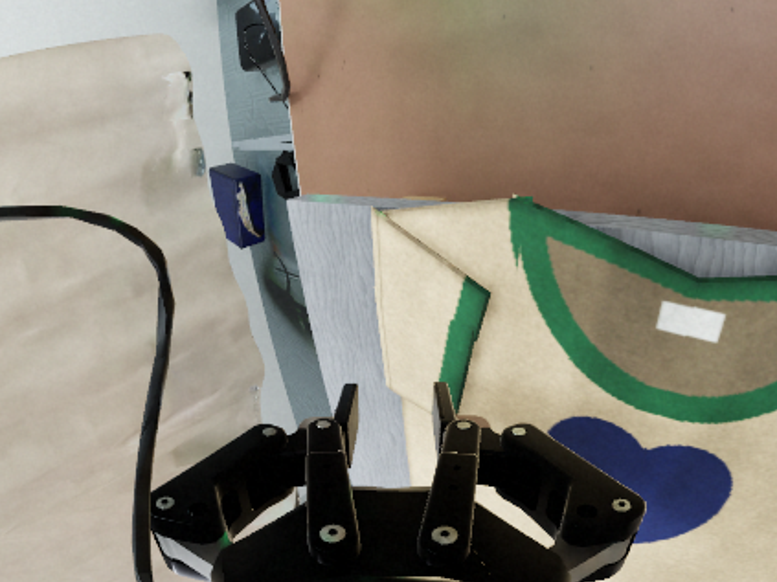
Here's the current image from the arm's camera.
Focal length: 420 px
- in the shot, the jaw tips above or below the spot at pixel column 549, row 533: above
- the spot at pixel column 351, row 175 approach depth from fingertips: 228 millimetres
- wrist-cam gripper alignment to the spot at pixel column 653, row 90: 150 millimetres right, 156 millimetres up
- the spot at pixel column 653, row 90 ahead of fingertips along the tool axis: 41 millimetres
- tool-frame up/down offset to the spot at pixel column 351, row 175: 110 millimetres up
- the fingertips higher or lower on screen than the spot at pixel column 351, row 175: lower
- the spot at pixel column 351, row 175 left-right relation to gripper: left
